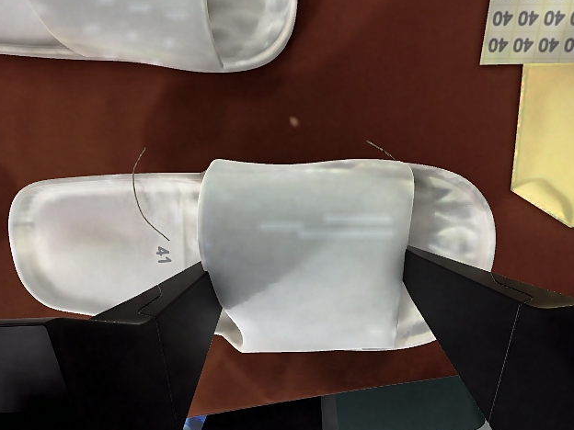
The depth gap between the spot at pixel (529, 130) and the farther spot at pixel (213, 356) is 6.0 centimetres.
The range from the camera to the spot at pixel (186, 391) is 7.2 centimetres.
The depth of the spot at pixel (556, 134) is 15.1 centimetres.
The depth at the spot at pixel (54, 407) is 3.9 centimetres.
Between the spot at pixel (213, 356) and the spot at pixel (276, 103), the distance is 19.9 centimetres.
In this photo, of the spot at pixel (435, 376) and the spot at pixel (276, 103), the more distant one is the spot at pixel (435, 376).
